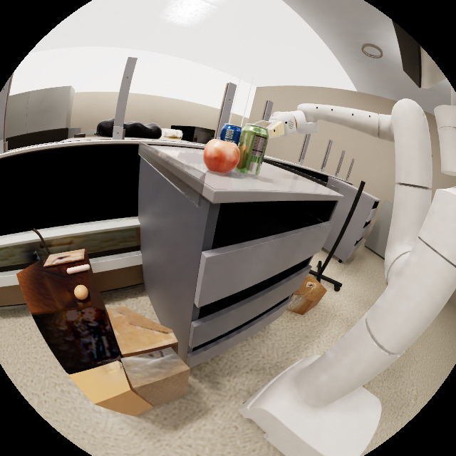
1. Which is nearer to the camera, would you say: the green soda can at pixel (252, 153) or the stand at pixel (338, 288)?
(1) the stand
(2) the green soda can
(2)
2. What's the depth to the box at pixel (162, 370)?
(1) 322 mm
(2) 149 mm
(1)
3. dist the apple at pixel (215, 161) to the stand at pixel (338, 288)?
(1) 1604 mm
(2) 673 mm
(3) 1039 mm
(1)
